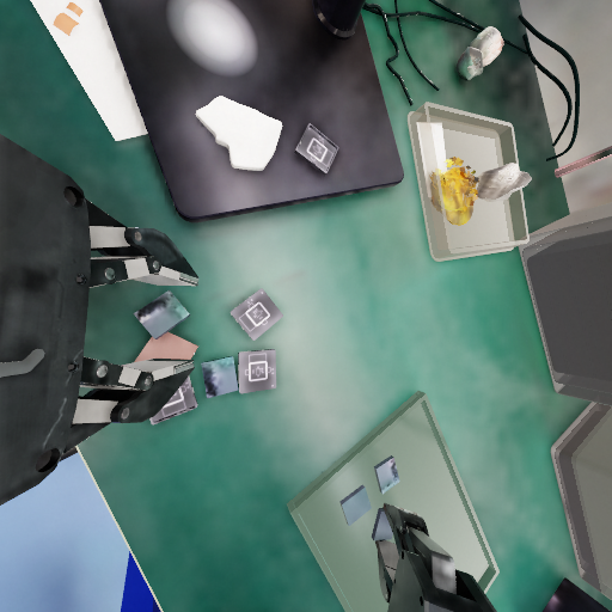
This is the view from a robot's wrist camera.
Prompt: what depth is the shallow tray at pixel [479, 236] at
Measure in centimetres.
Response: About 36.5 cm.

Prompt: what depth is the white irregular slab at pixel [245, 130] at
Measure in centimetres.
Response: About 21.3 cm.

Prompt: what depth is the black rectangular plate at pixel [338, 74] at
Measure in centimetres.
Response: About 26.1 cm.

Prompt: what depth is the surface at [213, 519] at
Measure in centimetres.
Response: About 21.4 cm.

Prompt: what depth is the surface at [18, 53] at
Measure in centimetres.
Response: About 17.3 cm.

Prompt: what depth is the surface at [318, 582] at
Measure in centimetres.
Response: About 25.0 cm.

